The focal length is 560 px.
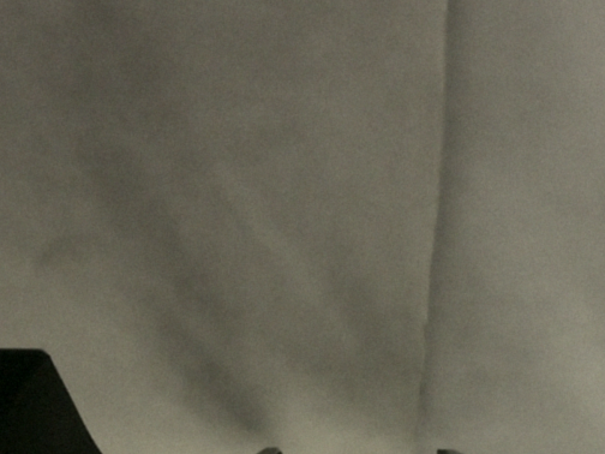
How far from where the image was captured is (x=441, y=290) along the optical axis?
0.413 feet

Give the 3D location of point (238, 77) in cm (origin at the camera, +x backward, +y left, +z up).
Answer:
(-10.0, 1.1, 2.6)

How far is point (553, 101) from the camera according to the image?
0.336 feet

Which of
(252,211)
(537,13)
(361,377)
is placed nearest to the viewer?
(537,13)

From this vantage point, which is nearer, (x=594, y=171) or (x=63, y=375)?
(x=594, y=171)

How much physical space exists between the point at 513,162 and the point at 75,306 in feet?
0.331

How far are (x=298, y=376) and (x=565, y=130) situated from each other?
0.271 ft

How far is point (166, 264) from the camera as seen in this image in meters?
0.124

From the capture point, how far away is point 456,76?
10.2 centimetres

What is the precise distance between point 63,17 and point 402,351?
0.314 feet

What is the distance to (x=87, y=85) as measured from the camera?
103 mm

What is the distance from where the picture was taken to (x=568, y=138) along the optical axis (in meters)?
0.106

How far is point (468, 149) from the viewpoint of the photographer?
4.28 inches

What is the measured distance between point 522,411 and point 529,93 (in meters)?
0.085

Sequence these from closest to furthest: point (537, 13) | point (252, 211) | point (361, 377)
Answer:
point (537, 13) < point (252, 211) < point (361, 377)

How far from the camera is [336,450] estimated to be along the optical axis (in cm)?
15.1

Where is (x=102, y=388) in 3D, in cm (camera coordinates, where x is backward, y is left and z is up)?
(-14.5, 4.9, -4.0)

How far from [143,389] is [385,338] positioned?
0.202 feet

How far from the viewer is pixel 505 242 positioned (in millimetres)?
118

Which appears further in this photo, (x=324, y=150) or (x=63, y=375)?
(x=63, y=375)

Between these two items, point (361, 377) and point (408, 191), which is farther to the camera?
point (361, 377)

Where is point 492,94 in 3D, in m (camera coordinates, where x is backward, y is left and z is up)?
(-0.103, -0.036, 0.025)
